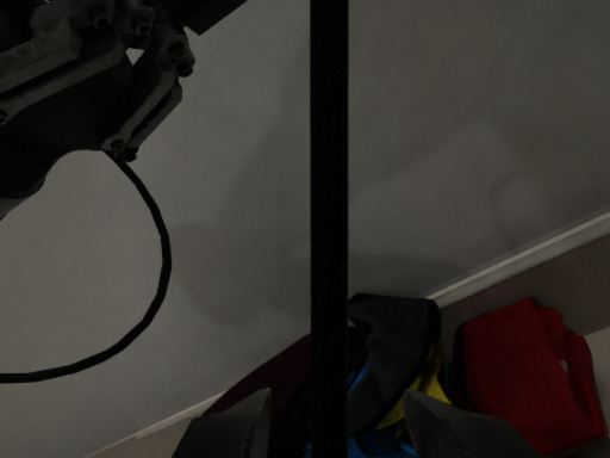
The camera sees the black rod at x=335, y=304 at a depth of 13.0 centimeters.
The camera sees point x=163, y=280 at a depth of 31.7 centimeters.
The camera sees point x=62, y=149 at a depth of 17.6 centimeters.
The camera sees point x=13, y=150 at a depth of 15.7 centimeters.
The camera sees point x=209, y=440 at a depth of 8.2 centimeters.
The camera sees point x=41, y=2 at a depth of 13.8 centimeters.
